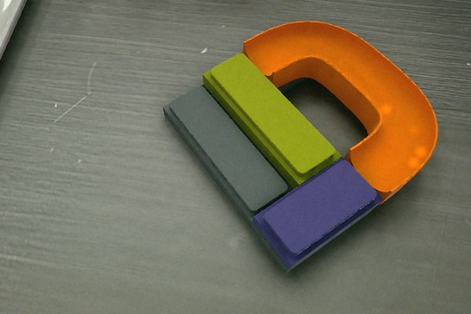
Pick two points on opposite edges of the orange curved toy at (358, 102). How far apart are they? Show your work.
Physical span ≈ 12.4 cm
Opposite edges: (288, 23), (419, 170)
Span in the image = √((419 - 288)² + (170 - 23)²) = 197 px
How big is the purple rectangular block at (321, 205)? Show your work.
Physical span ≈ 6.3 cm
Opposite edges: (269, 244), (362, 176)
Span in the image = √((362 - 269)² + (244 - 176)²) = 115 px
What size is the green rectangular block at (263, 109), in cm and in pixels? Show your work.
Physical span ≈ 9.3 cm
Opposite edges: (222, 62), (318, 173)
Span in the image = √((318 - 222)² + (173 - 62)²) = 147 px
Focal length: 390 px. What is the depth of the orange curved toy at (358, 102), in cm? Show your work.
Distance from the camera = focal length · physical span / span in the image = 390 · 12.4 / 197 = 24.5 cm
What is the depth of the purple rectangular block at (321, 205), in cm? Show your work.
Distance from the camera = focal length · physical span / span in the image = 390 · 6.3 / 115 = 21.4 cm
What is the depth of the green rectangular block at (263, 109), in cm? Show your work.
Distance from the camera = focal length · physical span / span in the image = 390 · 9.3 / 147 = 24.7 cm
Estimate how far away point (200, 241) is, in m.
0.223
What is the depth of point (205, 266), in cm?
21.7
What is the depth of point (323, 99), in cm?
26.4
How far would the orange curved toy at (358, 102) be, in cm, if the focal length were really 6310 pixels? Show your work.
Distance from the camera = focal length · physical span / span in the image = 6310 · 12.4 / 197 = 397.2 cm
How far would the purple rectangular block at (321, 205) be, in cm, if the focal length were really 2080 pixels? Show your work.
Distance from the camera = focal length · physical span / span in the image = 2080 · 6.3 / 115 = 113.9 cm
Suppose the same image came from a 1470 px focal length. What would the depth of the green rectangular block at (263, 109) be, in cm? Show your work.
Distance from the camera = focal length · physical span / span in the image = 1470 · 9.3 / 147 = 93.0 cm
